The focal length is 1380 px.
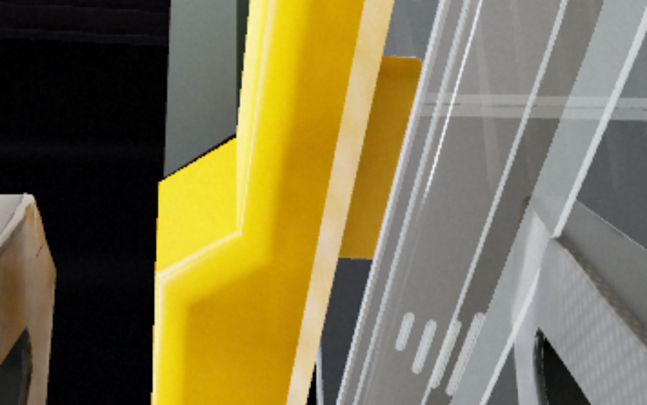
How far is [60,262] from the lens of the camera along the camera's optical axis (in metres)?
1.489

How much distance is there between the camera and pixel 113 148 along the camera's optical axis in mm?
1607

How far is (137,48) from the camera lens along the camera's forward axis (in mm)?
1610

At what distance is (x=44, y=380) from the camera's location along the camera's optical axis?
0.442 ft

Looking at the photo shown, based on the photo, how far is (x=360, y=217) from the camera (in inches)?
6.37

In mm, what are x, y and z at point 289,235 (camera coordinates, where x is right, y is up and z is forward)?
(-3, -3, 137)

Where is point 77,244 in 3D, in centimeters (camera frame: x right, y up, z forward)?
(-27.3, -4.6, 152.0)

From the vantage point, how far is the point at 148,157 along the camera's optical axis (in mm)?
1595

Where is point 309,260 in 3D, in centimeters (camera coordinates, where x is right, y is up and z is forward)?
(-0.1, -0.6, 14.1)

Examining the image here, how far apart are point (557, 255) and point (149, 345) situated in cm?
130.2

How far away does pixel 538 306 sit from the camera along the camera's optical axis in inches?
4.94

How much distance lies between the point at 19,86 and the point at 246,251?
1510 millimetres

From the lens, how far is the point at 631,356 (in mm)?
97

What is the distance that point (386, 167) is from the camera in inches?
6.07
